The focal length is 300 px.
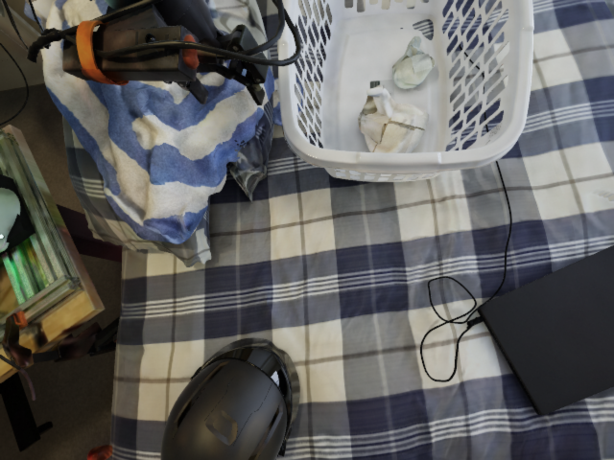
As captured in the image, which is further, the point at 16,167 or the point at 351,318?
the point at 16,167

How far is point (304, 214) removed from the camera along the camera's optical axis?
0.743 meters

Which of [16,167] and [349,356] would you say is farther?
[16,167]

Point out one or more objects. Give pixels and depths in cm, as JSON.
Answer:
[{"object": "black helmet", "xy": [241, 397], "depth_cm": 53.2}, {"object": "white laundry basket", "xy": [372, 50], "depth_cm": 80.4}, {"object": "small pale green cloth", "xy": [411, 64], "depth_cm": 71.1}, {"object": "small cream towel", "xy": [380, 118], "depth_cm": 67.6}]

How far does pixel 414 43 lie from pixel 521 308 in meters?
0.650

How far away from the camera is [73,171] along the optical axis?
65.6 cm

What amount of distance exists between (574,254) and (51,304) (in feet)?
3.771

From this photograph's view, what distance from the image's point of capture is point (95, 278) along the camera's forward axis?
1.490m

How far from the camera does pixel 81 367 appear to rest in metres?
1.386

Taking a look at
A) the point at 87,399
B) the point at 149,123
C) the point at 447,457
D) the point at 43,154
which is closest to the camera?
the point at 149,123

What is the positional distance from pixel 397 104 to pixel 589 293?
1.860ft

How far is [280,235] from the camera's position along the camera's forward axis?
0.739m

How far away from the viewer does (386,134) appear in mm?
679

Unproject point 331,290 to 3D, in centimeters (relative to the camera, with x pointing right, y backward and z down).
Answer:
(5.6, -69.5, 14.1)

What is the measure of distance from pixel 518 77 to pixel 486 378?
0.568m

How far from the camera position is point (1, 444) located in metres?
1.344

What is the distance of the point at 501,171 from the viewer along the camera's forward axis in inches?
27.82

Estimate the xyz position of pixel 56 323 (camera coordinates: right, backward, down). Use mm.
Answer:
(-550, -661, 205)
